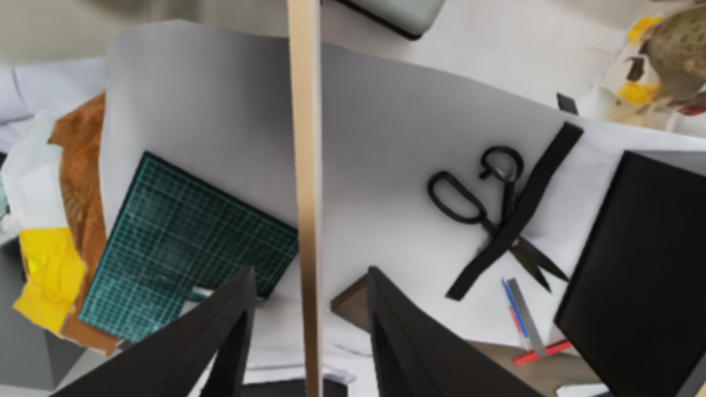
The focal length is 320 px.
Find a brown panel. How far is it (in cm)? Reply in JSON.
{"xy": [309, 48], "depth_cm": 8.7}
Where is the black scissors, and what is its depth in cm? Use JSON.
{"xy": [516, 170], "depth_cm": 36.9}
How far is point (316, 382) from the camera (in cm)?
14.7
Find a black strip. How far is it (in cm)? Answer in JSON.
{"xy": [541, 171], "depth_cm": 37.4}
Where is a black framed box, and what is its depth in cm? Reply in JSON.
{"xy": [665, 253], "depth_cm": 32.0}
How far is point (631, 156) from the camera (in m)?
0.36
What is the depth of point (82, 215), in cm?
58.0
